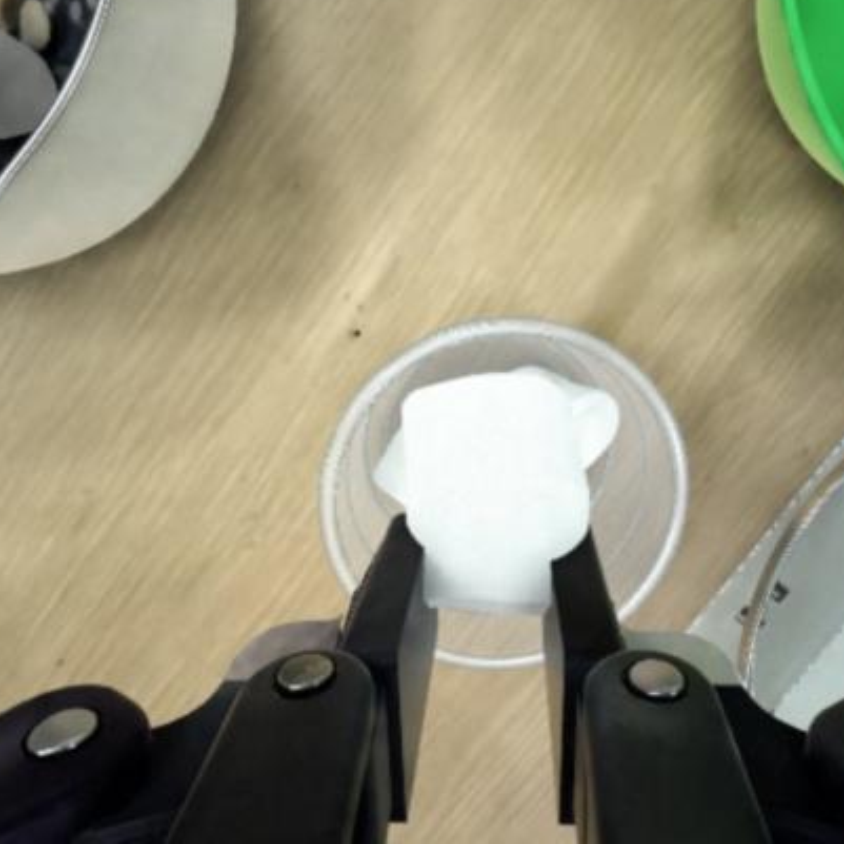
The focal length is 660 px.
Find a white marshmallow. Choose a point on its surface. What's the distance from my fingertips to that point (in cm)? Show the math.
Where the fingertips would meet: pixel (490, 574), depth ≈ 10.6 cm
White marshmallow: pixel (472, 447), depth ≈ 9.1 cm
Forward = object depth - fingertip depth = 9.1 - 10.6 = -1.5 cm
Right of the fingertips ≈ -0.2 cm
Down from the fingertips ≈ -2.1 cm
Distance = √(forward² + right² + down²) = √((-1.5)² + (-0.2)² + (-2.1)²) = 2.6 cm
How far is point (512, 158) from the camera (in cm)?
20.6
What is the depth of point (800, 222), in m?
0.222
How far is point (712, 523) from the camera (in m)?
0.242
